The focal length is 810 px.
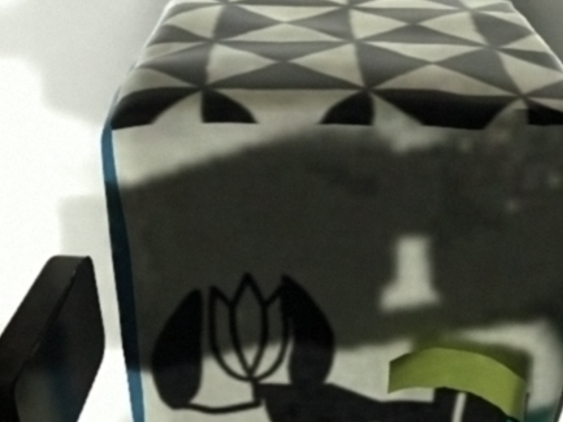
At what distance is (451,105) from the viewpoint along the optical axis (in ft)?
0.404

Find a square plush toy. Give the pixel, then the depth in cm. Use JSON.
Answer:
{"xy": [274, 148], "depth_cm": 12.2}

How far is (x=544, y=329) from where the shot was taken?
13.8cm

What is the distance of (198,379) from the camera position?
143mm

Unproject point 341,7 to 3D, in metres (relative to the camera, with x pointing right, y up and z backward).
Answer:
(0.013, 0.043, -0.169)

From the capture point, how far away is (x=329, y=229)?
5.12 inches

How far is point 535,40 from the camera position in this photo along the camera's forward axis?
0.153m

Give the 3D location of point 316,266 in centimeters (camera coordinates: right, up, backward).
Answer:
(0.6, -0.9, -13.3)

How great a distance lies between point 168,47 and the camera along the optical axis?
145mm

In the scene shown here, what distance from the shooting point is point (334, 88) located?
0.126 meters

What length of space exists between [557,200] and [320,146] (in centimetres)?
3.9

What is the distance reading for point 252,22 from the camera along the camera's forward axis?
0.157 metres

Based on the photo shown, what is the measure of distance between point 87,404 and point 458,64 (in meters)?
0.171

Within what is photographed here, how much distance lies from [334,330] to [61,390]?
0.045 metres
